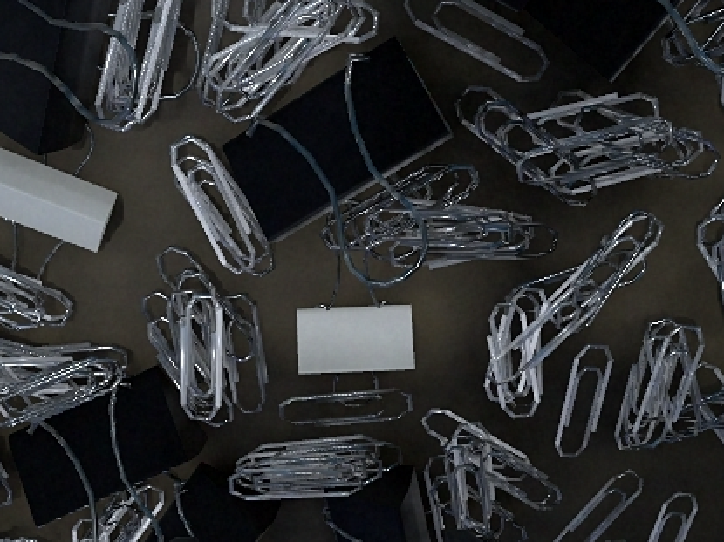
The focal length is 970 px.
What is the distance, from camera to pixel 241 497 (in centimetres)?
17.4

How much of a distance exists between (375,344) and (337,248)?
18mm

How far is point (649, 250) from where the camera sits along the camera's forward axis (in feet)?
0.54

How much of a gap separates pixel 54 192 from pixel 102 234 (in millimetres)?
10

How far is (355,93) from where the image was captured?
5.84 inches

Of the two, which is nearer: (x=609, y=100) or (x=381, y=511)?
(x=609, y=100)

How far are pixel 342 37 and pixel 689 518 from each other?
0.12 m

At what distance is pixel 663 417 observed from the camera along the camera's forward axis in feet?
0.58

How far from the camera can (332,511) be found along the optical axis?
18.4 centimetres

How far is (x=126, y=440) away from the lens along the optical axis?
169 mm

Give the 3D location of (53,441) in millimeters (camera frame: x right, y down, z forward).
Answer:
(-56, 31, 172)

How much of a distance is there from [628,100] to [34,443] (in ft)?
0.39

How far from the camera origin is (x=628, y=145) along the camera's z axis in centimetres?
15.6

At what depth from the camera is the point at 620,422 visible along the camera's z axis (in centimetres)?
17.8

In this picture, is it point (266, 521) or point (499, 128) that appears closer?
point (499, 128)

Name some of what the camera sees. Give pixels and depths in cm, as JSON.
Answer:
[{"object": "white binder clip", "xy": [368, 349], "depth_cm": 16.6}]

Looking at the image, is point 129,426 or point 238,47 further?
point 129,426

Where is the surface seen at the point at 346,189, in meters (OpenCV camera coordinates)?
(-0.002, -0.012, 0.147)
